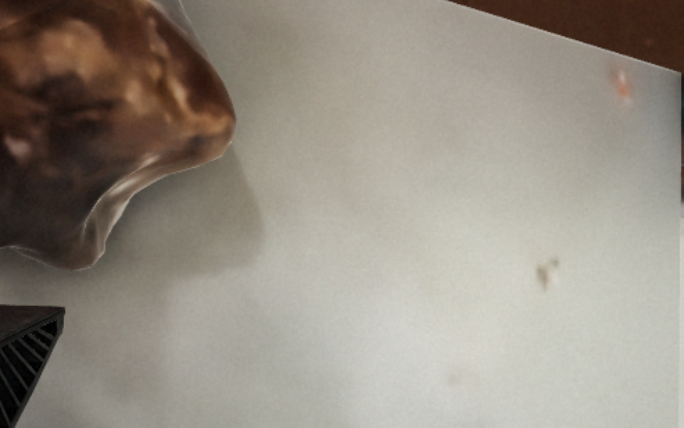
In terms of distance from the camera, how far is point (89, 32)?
0.198m

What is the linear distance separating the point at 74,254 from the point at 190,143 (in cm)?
4.5

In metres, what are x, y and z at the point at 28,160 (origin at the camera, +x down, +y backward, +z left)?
(-0.013, -0.198, 0.078)

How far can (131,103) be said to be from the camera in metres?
0.205

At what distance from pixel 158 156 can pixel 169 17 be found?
0.039 meters

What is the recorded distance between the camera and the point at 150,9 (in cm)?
21.2

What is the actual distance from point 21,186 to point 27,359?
5.1 cm

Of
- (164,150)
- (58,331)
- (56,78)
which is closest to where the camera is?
(58,331)

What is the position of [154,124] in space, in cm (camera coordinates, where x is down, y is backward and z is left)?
(-2.4, -21.1, 5.0)

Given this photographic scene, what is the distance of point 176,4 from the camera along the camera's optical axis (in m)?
0.240

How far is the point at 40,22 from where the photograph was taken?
0.642ft

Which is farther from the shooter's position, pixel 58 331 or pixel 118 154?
pixel 118 154

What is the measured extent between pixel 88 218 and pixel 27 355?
6.7 cm

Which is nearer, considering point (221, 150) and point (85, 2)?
point (85, 2)

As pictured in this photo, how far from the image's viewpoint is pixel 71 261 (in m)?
0.225

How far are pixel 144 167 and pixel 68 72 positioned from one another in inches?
1.49

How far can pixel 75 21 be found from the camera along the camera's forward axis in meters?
0.197

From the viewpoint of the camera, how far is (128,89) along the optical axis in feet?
0.672

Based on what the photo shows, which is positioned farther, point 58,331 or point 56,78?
point 56,78

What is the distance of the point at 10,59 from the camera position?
0.626ft

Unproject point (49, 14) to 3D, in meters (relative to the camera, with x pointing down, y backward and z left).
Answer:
(-0.049, -0.197, 0.073)

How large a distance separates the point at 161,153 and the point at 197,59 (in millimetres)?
28

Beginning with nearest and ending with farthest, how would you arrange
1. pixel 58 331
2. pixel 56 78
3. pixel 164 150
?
pixel 58 331 → pixel 56 78 → pixel 164 150
